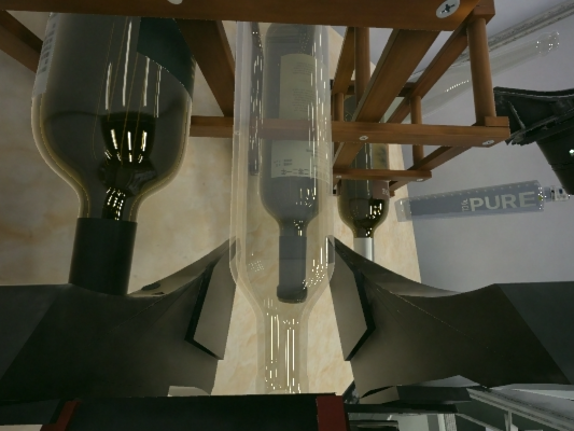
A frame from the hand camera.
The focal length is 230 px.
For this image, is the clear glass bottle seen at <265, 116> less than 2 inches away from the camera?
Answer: No.
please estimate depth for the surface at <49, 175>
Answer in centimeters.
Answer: About 16 centimeters from the camera.
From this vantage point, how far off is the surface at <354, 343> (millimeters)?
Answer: 94 millimeters, roughly.
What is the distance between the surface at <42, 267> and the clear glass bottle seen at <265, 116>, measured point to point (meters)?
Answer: roughly 0.19 meters
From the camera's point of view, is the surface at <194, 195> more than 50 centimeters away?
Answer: No.
